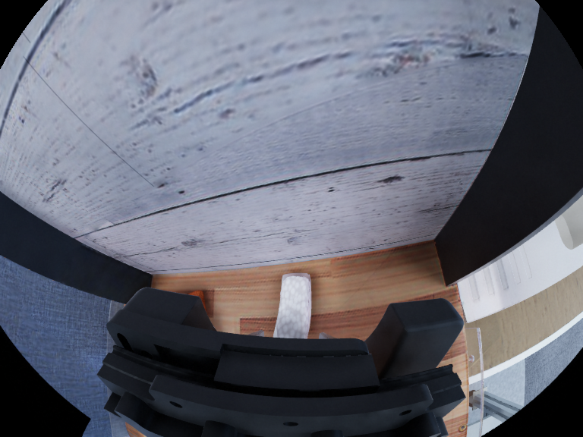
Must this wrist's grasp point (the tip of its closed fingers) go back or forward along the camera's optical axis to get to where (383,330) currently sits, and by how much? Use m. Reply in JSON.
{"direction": "back", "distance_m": 0.095}

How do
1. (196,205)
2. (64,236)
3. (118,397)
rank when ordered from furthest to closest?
(64,236), (196,205), (118,397)

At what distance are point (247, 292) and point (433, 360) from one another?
18.5 centimetres

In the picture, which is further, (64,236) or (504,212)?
(64,236)

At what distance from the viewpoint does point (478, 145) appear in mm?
76

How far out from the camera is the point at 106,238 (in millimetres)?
149

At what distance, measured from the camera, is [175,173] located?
89 millimetres

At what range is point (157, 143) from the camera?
7.3 cm

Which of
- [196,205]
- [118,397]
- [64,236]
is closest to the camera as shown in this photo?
[118,397]

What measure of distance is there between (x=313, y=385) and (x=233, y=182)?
8.6cm

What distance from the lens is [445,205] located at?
12.5 cm

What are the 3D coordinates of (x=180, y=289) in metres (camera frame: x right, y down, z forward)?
(-0.128, 0.082, 0.229)

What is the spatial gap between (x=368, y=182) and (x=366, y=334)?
13.0 cm

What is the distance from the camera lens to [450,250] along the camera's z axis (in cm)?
14.7

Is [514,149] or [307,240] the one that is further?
[307,240]

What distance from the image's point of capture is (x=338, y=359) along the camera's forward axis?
0.036 metres

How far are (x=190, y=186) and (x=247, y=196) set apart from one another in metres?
0.029

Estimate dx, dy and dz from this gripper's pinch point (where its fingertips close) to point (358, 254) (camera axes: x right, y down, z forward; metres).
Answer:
(0.061, -0.052, 0.049)

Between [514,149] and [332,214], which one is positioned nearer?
[514,149]

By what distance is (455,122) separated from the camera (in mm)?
67

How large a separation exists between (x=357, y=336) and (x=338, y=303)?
3.3 cm

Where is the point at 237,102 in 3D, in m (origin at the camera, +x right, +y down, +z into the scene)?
(-0.017, -0.036, 0.062)

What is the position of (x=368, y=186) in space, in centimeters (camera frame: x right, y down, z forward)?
(3.8, -1.6, 10.5)

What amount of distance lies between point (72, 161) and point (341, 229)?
16.4cm

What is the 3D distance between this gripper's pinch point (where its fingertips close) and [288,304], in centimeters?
2.7

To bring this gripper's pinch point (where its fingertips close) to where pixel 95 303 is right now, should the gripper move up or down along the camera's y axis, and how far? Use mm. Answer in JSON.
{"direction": "down", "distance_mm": 48}

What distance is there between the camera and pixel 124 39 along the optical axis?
0.035 meters
